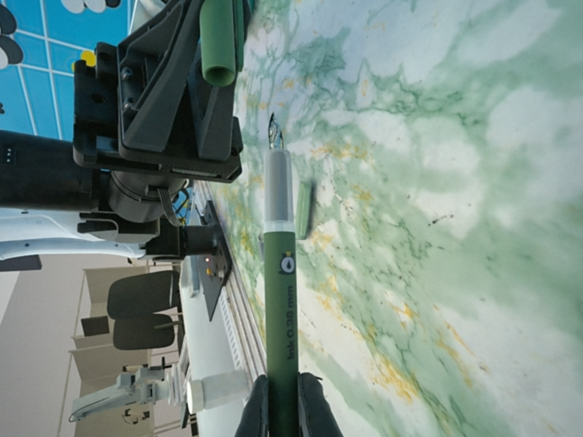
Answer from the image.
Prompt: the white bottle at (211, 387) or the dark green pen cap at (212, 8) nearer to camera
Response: That would be the dark green pen cap.

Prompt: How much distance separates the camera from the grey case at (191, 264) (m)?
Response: Its depth is about 0.719 m.

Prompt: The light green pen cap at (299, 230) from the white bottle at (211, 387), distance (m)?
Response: About 0.285 m apart.

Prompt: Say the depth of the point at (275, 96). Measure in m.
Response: Roughly 0.346 m from the viewpoint.

